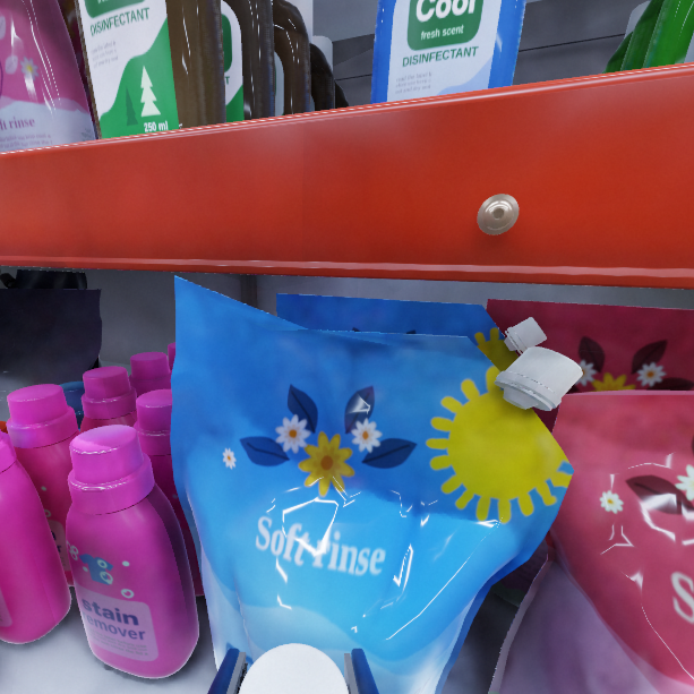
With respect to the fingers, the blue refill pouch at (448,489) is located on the right.
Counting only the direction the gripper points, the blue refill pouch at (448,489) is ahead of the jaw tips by 30 millimetres.
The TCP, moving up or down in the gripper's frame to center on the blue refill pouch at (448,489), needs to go 59 millimetres up.
